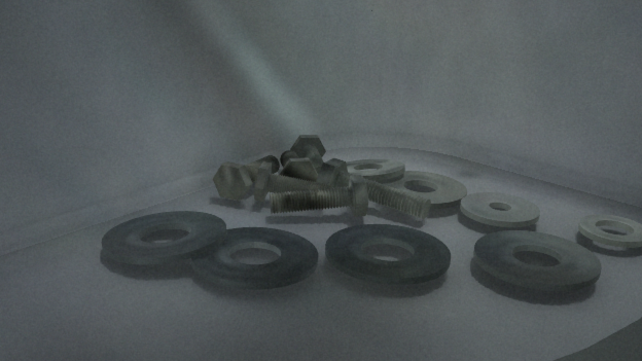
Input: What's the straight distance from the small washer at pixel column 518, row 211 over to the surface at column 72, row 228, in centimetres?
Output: 11.5
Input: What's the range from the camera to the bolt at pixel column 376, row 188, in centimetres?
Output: 20.7
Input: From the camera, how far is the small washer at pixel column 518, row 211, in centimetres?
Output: 20.5
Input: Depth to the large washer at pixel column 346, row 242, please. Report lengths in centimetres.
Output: 18.1
